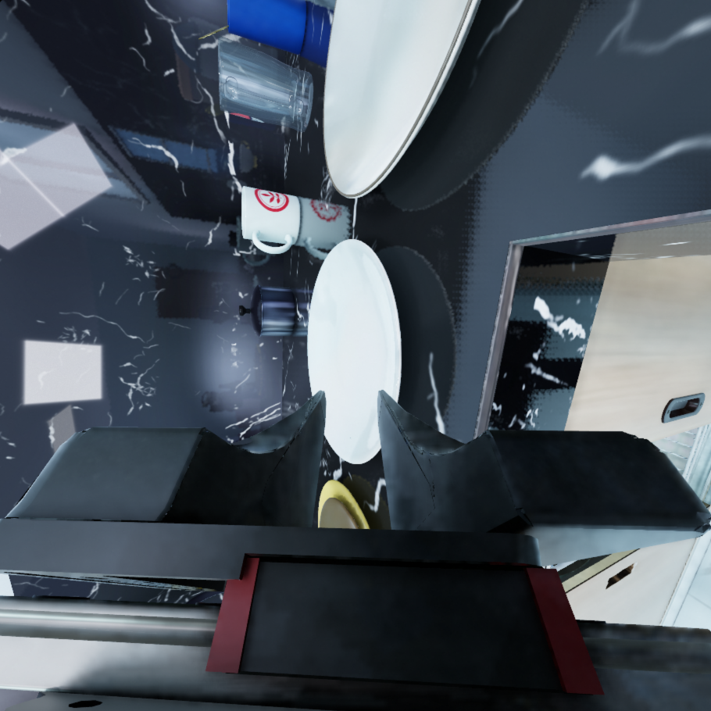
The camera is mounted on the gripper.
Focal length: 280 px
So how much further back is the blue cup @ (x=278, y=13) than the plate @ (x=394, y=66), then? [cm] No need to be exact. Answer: Just about 20 cm.
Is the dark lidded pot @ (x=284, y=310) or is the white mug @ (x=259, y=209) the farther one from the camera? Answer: It would be the dark lidded pot.
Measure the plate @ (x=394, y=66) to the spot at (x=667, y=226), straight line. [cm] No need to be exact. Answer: My estimate is 24 cm.
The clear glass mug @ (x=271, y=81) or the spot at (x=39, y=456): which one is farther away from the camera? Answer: The spot at (x=39, y=456) is the more distant one.
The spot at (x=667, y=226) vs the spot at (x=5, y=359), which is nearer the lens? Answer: That would be the spot at (x=667, y=226).
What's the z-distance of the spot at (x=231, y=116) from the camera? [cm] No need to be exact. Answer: 57 cm, roughly.
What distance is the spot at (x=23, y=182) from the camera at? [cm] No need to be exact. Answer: It's roughly 46 cm from the lens.
